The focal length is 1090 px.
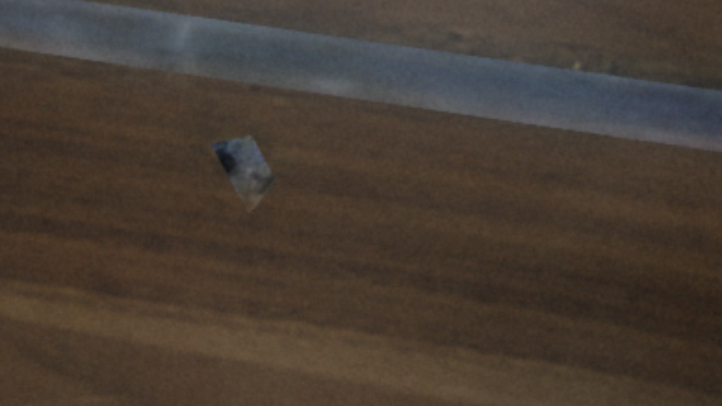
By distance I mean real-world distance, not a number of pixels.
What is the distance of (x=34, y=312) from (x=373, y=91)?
100mm

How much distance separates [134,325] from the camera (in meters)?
0.273

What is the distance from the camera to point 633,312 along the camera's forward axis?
0.854ft

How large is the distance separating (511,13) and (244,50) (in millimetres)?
74

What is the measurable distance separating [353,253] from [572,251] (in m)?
0.055

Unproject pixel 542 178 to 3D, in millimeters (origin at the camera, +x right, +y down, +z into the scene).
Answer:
(47, -6, 276)

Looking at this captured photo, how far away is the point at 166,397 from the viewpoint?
0.265 m

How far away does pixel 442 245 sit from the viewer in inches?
10.72

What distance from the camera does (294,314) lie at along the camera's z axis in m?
0.270

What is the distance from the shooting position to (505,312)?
0.866 ft

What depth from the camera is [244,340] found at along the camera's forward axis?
269 mm

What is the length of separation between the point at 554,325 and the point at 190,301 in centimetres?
8.9

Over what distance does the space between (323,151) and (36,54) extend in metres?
0.085

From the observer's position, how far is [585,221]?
27.1 centimetres

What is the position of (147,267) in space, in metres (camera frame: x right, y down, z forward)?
(-0.052, 0.016, 0.278)

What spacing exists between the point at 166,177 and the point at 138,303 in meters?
0.034

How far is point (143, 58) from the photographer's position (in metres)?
0.302

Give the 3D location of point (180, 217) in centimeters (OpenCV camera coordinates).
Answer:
(-4.5, 0.4, 28.3)
